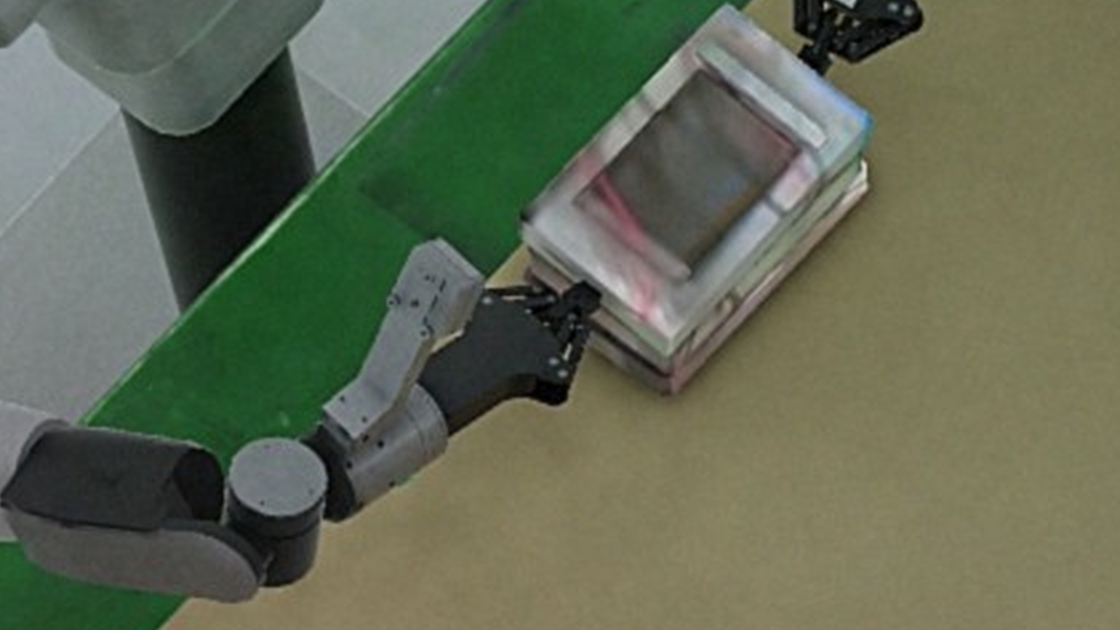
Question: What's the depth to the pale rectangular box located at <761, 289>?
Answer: 11.2 feet.

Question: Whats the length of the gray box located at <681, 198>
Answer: Somewhere around 0.7 feet.

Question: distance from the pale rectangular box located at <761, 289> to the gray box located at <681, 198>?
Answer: About 0.3 feet apart.

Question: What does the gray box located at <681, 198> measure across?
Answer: Around 0.4 feet, I'd say.

